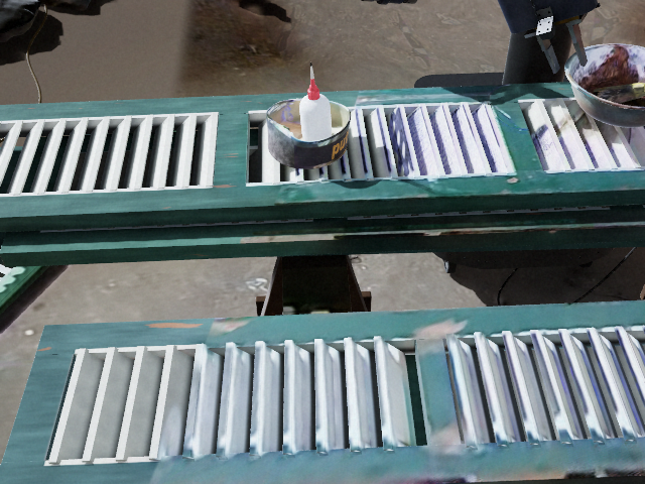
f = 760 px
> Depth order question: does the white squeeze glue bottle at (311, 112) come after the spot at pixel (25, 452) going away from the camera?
yep
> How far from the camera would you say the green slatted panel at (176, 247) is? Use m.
1.31 m
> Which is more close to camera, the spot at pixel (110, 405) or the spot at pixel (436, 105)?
the spot at pixel (110, 405)
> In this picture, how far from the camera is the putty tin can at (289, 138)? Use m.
1.36 m
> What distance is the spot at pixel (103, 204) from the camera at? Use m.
1.33 m
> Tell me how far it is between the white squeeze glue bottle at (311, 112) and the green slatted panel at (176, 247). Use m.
0.34 m
